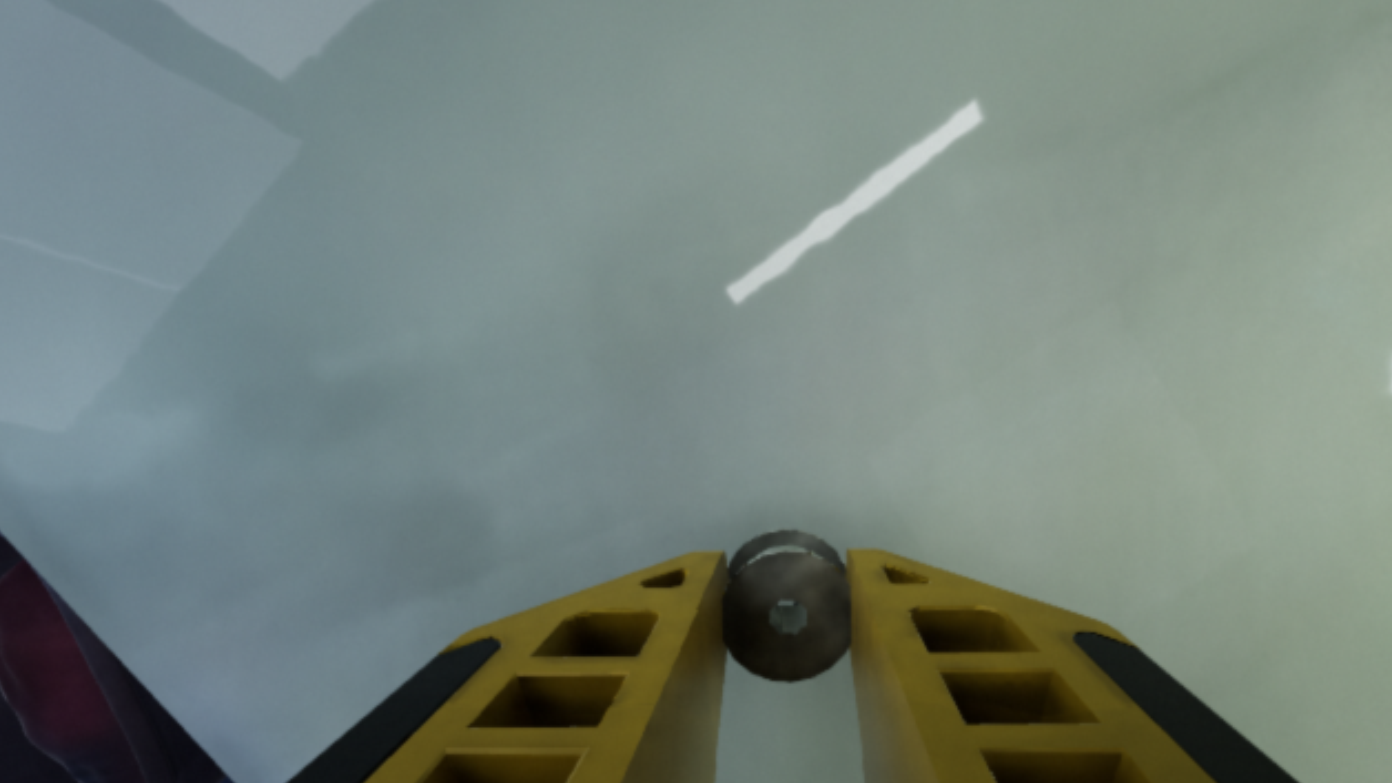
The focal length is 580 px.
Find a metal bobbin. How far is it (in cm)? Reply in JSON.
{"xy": [799, 555], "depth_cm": 8.6}
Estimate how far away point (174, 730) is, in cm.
51.6
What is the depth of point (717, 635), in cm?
8.3
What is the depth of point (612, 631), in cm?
7.0
